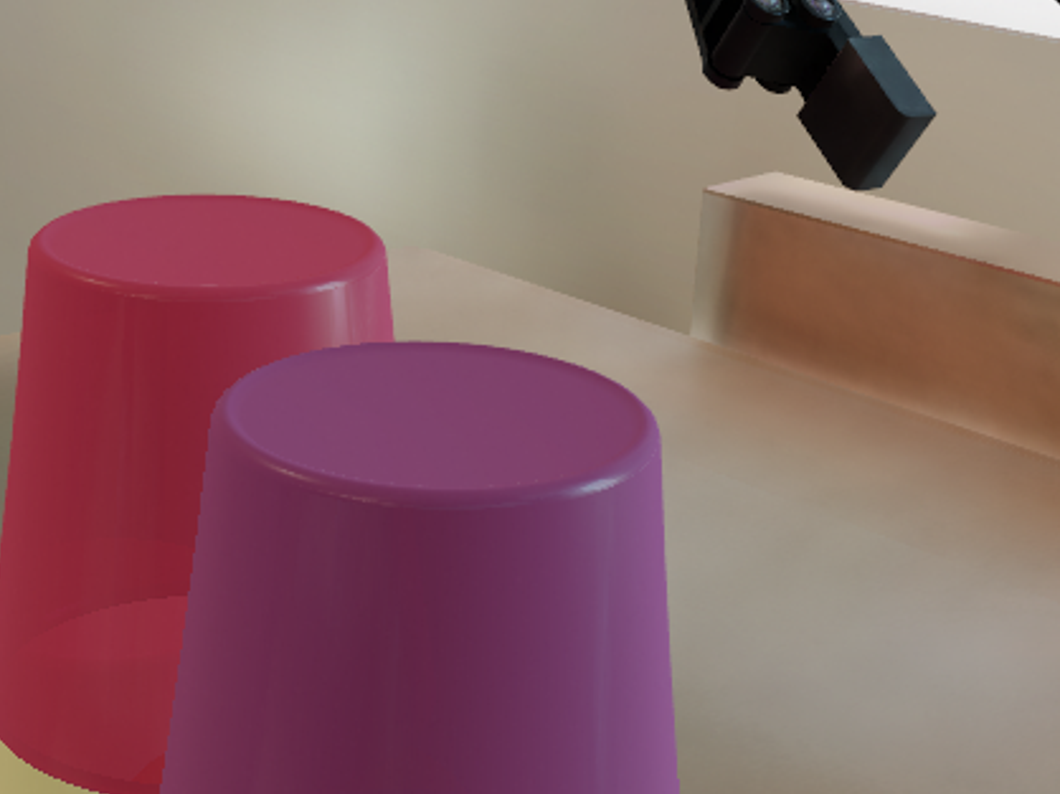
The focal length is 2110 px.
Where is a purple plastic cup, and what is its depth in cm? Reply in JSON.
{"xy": [475, 757], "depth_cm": 24.8}
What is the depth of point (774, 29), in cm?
35.1
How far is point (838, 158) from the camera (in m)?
0.356
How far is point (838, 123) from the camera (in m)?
0.355
